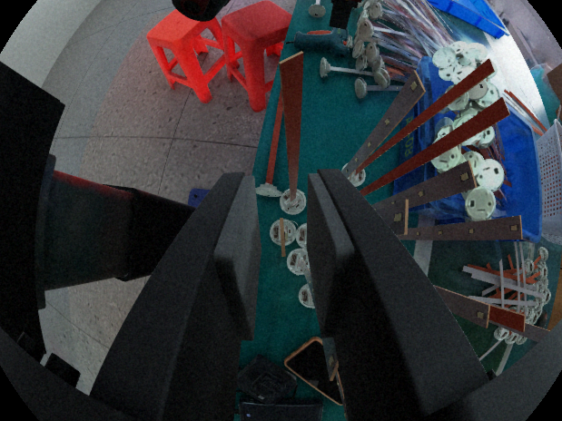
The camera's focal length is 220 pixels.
From the viewpoint of this photo, the point at 200,194 is 110 cm away.
The point at 73,237 and the red plastic stool at 252,22 sit about 99 cm from each other.
Measured point to point, the point at 200,194 and the point at 206,97 are 58 cm apart.
From the lens, the point at 342,161 is about 36 cm away.
Comparing the point at 206,97 with the red plastic stool at 252,22, the object at greater depth is the point at 206,97.
The nearer to the camera, of the point at 177,47 and the point at 73,237, is the point at 73,237.
The point at 424,113 appears at a camera distance of 14 cm.
From where the picture was taken, the point at 34,245 is about 12 cm away.
